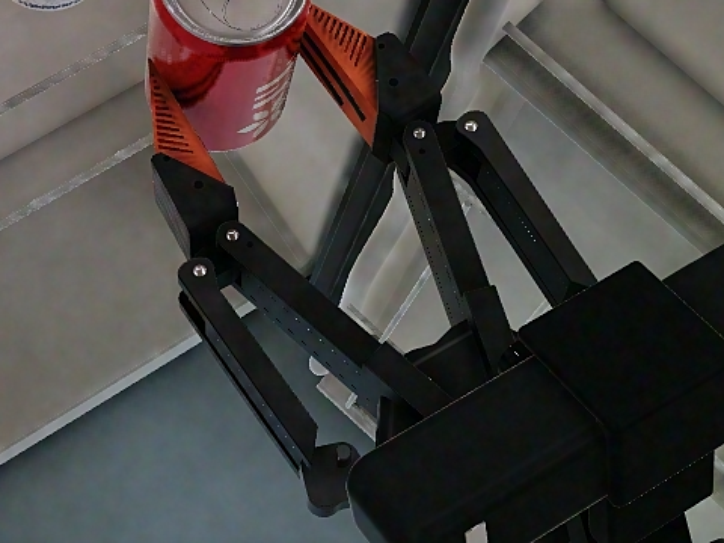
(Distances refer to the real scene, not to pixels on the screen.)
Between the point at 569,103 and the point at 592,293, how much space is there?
0.279 metres

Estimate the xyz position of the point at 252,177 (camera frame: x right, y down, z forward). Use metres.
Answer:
(-0.082, -0.071, 1.319)

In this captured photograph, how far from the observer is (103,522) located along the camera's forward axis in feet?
4.238

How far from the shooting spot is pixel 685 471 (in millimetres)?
497

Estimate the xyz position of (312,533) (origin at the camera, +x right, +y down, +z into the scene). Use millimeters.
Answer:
(-37, 196, 1313)

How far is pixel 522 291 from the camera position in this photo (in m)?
1.053

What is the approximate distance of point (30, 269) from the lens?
4.199ft

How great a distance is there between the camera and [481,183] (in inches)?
25.33

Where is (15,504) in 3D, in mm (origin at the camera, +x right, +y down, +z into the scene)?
(-255, 172, 1286)

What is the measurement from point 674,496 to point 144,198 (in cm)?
85.3

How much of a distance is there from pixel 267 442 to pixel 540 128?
0.511 m

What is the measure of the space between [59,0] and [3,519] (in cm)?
48.3

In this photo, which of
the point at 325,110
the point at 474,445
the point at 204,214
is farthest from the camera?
the point at 325,110

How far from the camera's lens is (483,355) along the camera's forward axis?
59.6 centimetres

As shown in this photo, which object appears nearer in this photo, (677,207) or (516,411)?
(516,411)

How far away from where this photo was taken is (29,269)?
1.280m

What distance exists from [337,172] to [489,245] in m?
0.152

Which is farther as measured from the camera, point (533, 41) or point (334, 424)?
point (334, 424)

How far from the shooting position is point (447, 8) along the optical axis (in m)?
0.863

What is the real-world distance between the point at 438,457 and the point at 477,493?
0.61 inches

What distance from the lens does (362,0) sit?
958mm

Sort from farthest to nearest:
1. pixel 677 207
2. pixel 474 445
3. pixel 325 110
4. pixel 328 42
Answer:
1. pixel 325 110
2. pixel 677 207
3. pixel 328 42
4. pixel 474 445

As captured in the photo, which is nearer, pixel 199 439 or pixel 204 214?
pixel 204 214
